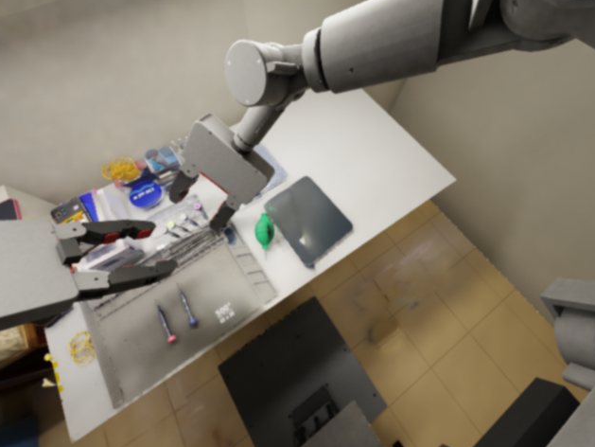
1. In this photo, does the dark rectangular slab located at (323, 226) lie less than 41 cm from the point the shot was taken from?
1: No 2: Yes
1
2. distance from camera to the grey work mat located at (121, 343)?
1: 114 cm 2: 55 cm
2
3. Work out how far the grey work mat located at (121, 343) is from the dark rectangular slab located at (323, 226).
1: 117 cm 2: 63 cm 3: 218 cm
2
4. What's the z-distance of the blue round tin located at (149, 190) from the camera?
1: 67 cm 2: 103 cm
1
